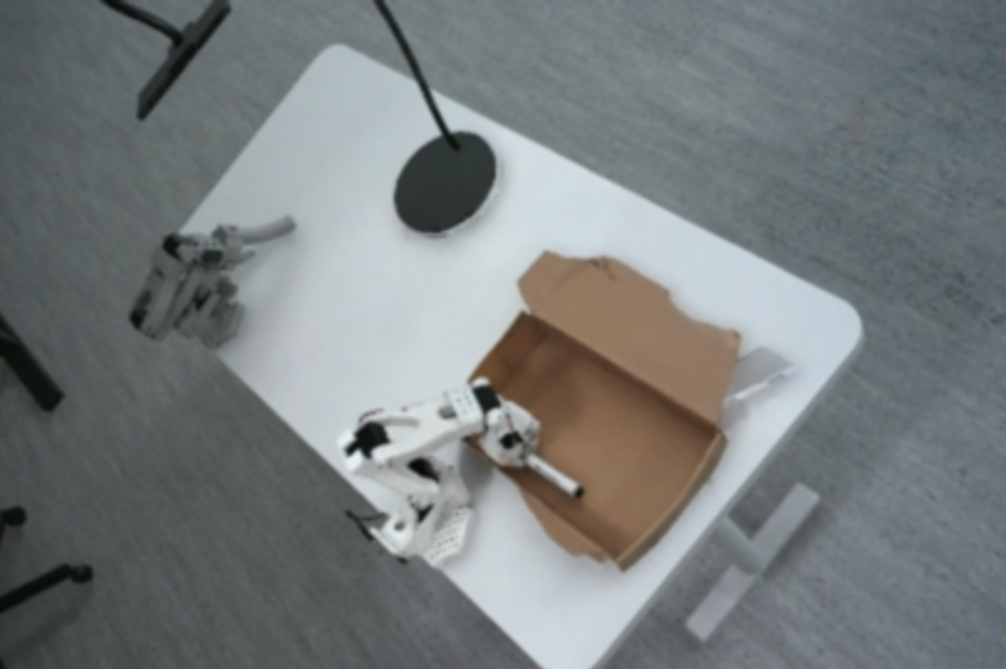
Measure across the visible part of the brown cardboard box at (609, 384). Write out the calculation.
Physical span ≈ 30.5 cm
Endpoints: (521, 495), (673, 304)
Span in pixels = √((673 - 521)² + (495 - 304)²) = 244 px
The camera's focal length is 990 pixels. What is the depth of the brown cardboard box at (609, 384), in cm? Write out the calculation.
Depth = focal length × physical span / span in pixels = 990 × 30.5 / 244 = 123.8 cm
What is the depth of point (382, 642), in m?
2.139
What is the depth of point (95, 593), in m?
2.607
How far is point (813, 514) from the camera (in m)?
1.806
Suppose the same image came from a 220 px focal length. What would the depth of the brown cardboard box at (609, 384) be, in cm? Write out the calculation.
Depth = focal length × physical span / span in pixels = 220 × 30.5 / 244 = 27.5 cm
